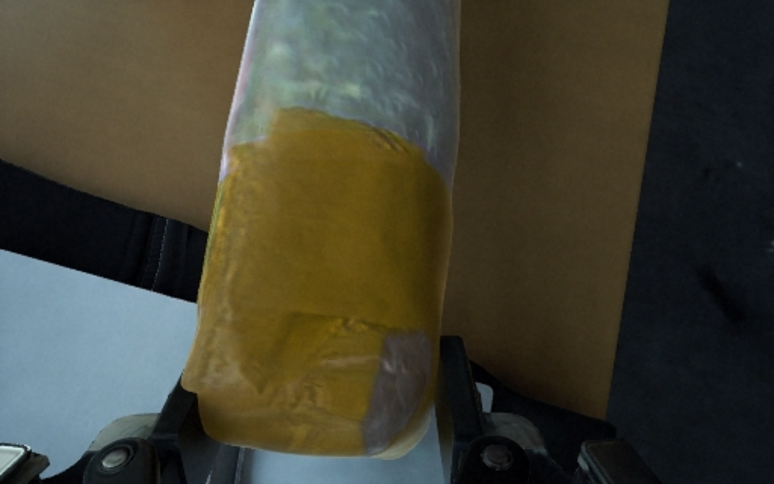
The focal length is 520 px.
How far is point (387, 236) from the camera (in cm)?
12.8
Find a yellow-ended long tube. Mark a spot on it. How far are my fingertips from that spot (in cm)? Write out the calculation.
Where the fingertips would meet: at (335, 353), depth ≈ 14.4 cm
Yellow-ended long tube: at (315, 381), depth ≈ 11.3 cm
Forward = object depth − fingertip depth = 11.3 − 14.4 = -3.1 cm
Right of the fingertips ≈ -0.1 cm
Down from the fingertips ≈ -0.1 cm
Straight-line distance = √(forward² + right² + down²) = √((-3.1)² + (-0.1)² + (-0.1)²) = 3.1 cm
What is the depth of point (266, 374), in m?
0.114
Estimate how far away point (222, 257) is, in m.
0.127
